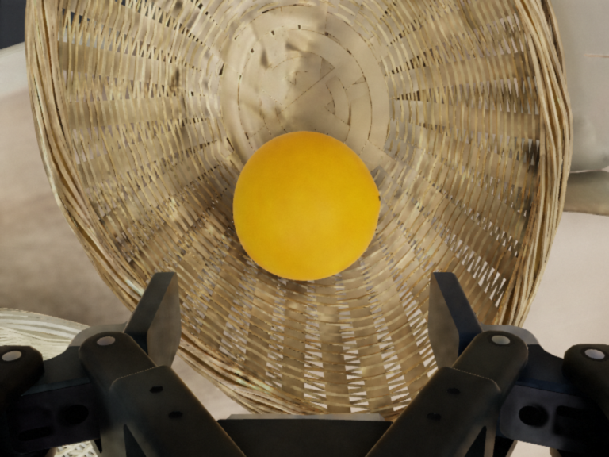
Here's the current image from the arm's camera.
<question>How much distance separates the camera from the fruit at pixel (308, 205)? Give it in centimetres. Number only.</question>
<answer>24.2</answer>
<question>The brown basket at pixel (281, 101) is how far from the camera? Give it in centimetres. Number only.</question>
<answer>28.1</answer>
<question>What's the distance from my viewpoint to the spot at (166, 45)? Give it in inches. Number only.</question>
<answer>10.5</answer>
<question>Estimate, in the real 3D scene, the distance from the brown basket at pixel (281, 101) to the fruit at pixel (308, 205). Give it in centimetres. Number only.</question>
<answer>6.0</answer>
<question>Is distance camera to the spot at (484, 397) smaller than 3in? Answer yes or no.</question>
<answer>No.</answer>
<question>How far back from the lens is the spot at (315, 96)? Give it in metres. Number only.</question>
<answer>0.280</answer>
